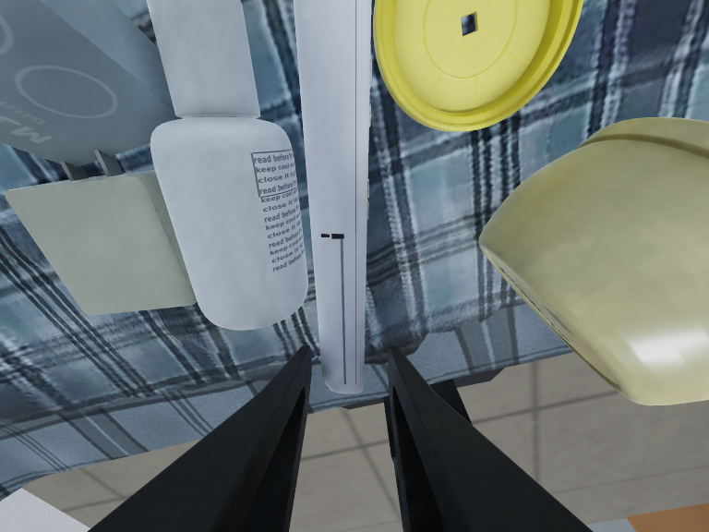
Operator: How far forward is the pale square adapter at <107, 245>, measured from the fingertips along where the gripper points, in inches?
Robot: 0.2 in
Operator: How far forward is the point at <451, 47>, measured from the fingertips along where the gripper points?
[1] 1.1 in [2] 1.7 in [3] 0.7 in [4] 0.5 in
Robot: [1] 1.1 in
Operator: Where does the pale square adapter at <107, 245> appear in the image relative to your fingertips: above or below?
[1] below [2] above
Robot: [2] above
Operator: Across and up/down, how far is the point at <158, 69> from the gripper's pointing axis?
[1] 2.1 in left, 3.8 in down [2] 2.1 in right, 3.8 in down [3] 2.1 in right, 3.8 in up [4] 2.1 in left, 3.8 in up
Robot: [4] 2.1 in left, 3.8 in up
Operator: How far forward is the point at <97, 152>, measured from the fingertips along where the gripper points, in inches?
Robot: 0.5 in
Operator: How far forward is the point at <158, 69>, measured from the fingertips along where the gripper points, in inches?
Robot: 0.5 in
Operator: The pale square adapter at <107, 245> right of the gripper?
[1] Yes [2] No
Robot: [2] No
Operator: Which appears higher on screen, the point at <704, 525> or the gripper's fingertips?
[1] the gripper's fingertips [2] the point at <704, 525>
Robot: [1] the gripper's fingertips
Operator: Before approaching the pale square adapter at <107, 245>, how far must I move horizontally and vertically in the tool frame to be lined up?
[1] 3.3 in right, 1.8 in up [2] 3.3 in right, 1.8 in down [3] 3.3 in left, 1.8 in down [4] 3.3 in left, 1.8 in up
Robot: [4] 3.3 in left, 1.8 in up
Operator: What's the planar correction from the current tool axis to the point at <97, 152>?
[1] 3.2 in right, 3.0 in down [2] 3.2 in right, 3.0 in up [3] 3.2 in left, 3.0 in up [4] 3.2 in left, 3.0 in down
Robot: [3] 3.2 in left, 3.0 in up
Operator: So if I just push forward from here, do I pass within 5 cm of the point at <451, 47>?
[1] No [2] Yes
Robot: [1] No
